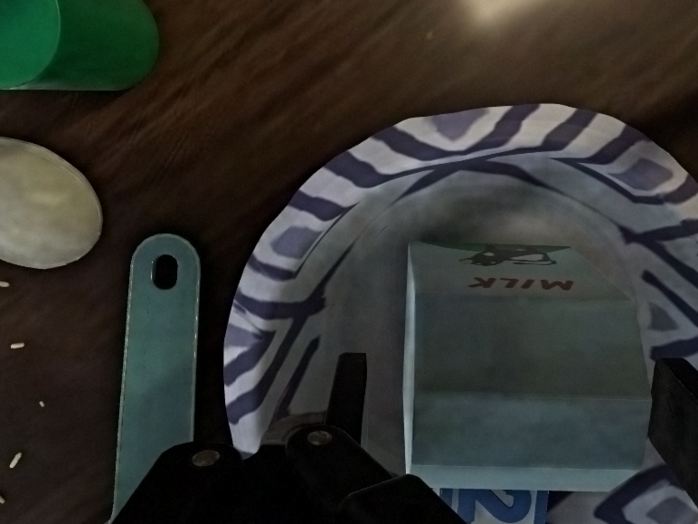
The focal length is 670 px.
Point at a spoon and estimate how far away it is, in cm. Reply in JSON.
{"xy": [14, 185], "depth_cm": 18.8}
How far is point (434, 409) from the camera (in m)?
0.140
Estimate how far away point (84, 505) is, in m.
0.229
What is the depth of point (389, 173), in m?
0.165
